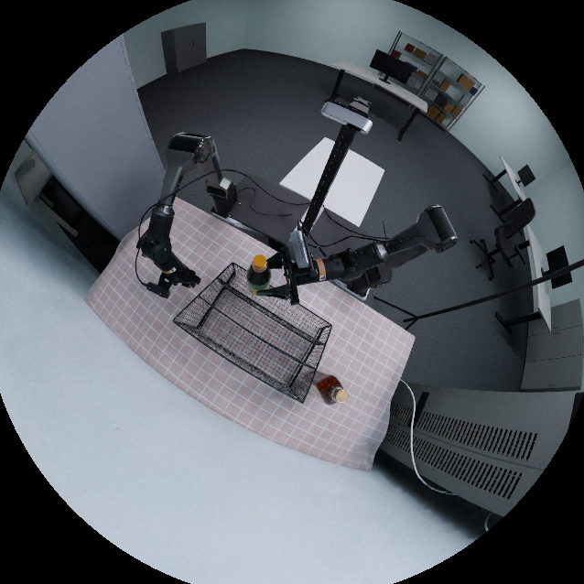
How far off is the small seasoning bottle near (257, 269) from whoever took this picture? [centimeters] 40.9cm
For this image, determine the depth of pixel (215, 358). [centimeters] 64.8cm
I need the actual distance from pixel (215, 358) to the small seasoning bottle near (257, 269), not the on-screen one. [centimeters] 40.0cm
